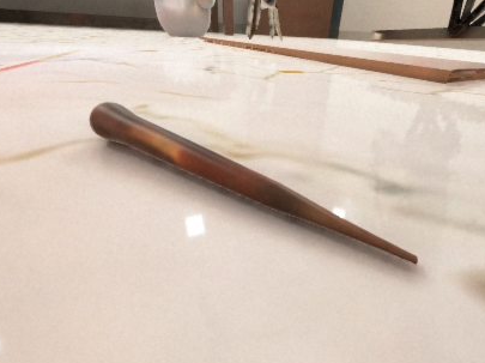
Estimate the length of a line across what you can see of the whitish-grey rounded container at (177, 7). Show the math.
Real span ≈ 20.2 cm
Endpoints: (155, 7), (210, 9)
Span in pixels = sqrt((210 - 155)^2 + (9 - 7)^2) = 55 px
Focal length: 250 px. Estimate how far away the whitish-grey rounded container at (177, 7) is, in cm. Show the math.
Depth = focal length * real span / span in pixels = 250 * 20.2 / 55 = 91.8 cm
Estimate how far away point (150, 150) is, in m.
0.08
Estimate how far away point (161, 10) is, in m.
0.95
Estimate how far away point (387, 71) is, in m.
0.32
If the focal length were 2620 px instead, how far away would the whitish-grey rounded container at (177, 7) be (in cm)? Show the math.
Depth = focal length * real span / span in pixels = 2620 * 20.2 / 55 = 962.3 cm
